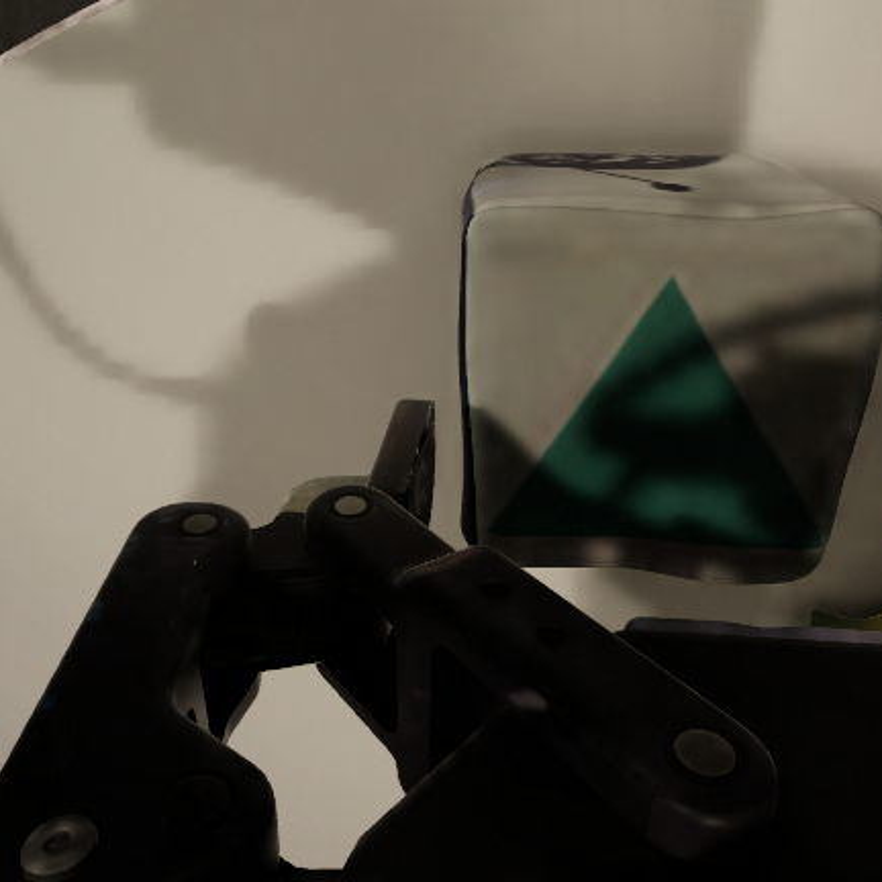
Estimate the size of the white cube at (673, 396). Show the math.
Real span ≈ 9.2 cm
Endpoints: (658, 573), (694, 155)
Span in pixels = √((694 - 658)² + (573 - 155)²) = 420 px
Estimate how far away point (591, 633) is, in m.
0.080
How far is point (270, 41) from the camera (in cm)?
21.0
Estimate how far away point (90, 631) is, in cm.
8.5
